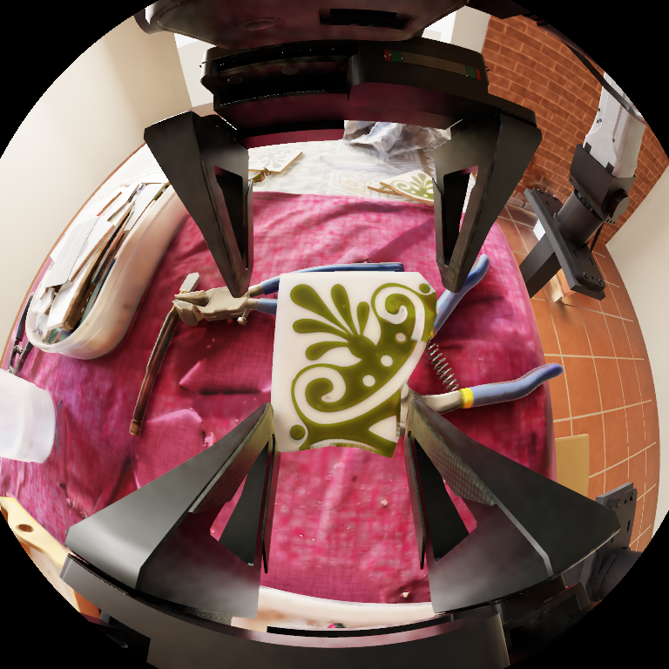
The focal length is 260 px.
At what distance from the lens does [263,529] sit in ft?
0.22

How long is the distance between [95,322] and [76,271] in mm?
62

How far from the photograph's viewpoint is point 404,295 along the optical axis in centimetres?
11.7

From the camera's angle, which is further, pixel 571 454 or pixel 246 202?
pixel 571 454

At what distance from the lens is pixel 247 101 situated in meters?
0.07

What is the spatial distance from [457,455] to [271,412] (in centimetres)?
6.7

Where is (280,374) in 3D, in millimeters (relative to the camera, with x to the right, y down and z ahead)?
(-22, 16, 103)

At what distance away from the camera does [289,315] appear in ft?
0.38

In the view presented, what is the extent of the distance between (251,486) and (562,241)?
42.7 cm

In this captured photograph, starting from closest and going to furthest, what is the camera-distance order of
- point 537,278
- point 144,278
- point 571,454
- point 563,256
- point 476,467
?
1. point 476,467
2. point 144,278
3. point 563,256
4. point 537,278
5. point 571,454

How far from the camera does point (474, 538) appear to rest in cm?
3.9

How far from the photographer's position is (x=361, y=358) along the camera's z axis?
0.345 ft

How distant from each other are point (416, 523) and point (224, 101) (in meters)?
0.17

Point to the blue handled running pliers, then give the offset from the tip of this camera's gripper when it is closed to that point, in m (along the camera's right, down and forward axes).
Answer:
(221, 300), offset (-0.089, -0.058, 0.093)

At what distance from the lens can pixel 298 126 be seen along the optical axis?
9.3cm

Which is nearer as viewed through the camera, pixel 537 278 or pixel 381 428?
pixel 381 428

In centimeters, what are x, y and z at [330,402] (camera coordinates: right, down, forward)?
(-0.2, 2.6, 9.8)

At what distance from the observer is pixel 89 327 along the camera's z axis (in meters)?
0.14
